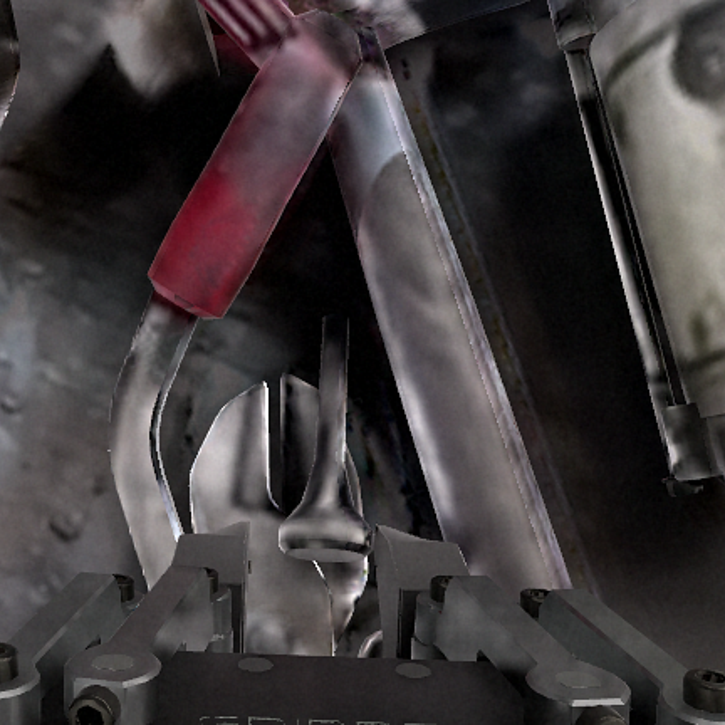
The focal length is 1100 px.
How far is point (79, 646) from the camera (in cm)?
14.1
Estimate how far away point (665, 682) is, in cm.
12.3
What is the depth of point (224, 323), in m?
0.277
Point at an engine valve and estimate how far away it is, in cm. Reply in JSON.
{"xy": [312, 522], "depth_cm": 23.5}
